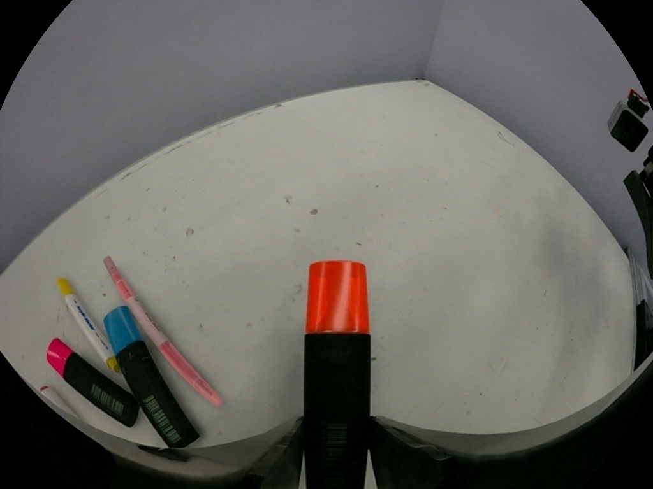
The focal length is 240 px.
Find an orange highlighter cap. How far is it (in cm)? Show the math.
Pixel: (332, 310)
Edges: (337, 260), (337, 332)
Span in pixels = 332 - 260 = 72 px
True span ~ 3.0 cm
Distance = focal length * true span / span in pixels = 240 * 3.0 / 72 = 10.0 cm
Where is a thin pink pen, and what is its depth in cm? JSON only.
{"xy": [158, 339], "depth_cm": 12.5}
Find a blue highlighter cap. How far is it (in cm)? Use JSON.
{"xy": [117, 326], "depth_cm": 11.6}
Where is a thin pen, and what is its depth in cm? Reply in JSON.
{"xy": [97, 335], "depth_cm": 11.5}
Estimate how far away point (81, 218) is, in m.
0.179
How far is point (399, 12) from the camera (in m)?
0.329
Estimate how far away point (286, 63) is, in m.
0.312
